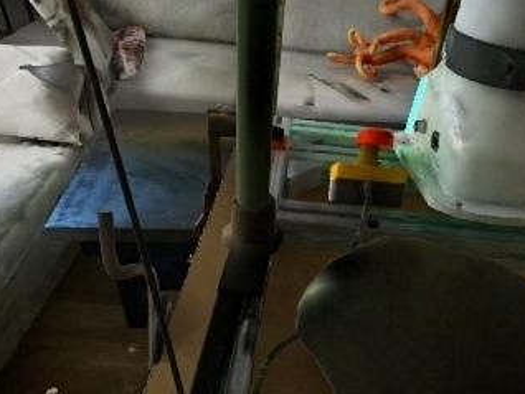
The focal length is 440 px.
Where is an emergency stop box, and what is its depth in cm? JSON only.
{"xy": [392, 185], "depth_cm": 47.4}
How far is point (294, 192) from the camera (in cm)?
53.7
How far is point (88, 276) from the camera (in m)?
1.40
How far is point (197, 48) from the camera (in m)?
1.87
